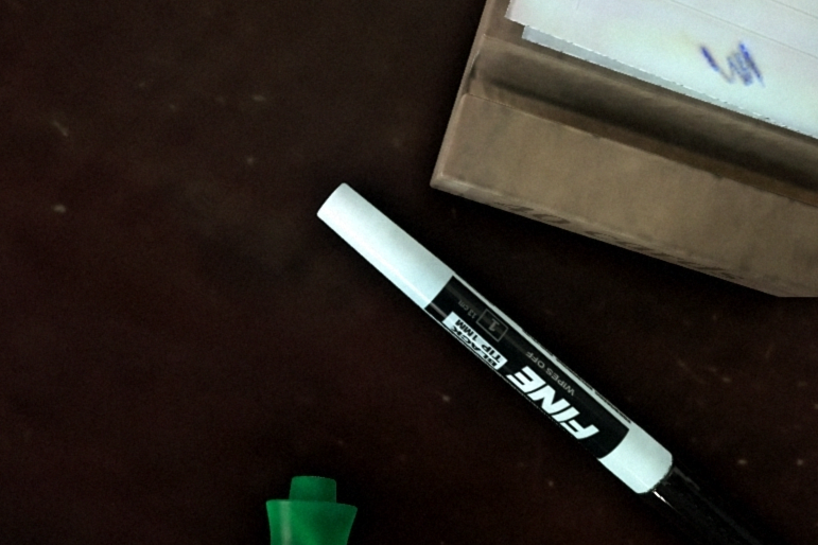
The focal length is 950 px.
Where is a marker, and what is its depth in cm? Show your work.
Location: (620, 456)
Edge pixels: (328, 198), (660, 479)
Size in the image = √((660 - 328)² + (479 - 198)²) = 435 px
Actual size ≈ 8.9 cm
Depth = focal length × actual size / size in the image = 950 × 8.9 / 435 = 19.4 cm
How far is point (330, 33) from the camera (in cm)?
20.0
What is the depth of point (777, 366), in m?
0.208
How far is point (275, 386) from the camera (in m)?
0.201
